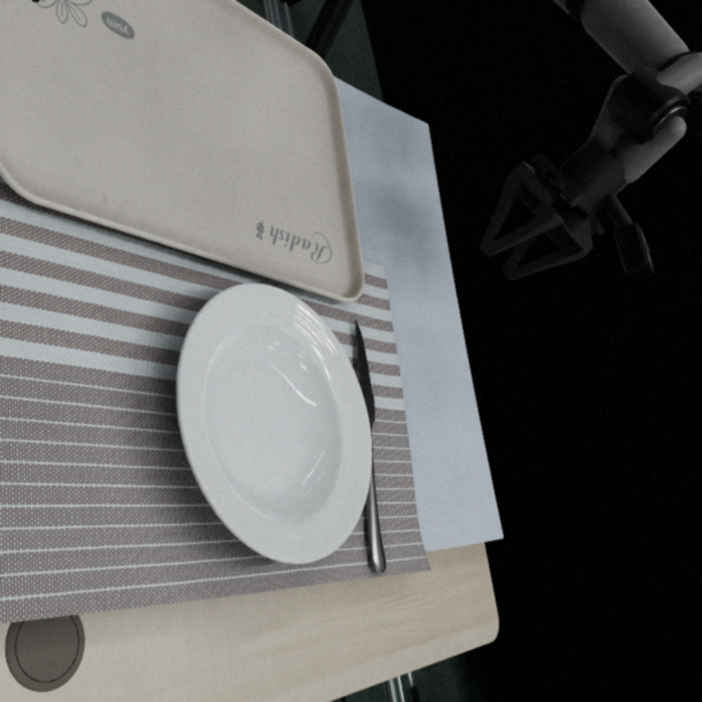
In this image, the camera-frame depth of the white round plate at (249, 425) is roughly 0.654m.
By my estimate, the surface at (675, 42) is 0.838m from the camera.
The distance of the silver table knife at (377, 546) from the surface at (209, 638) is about 0.182m.
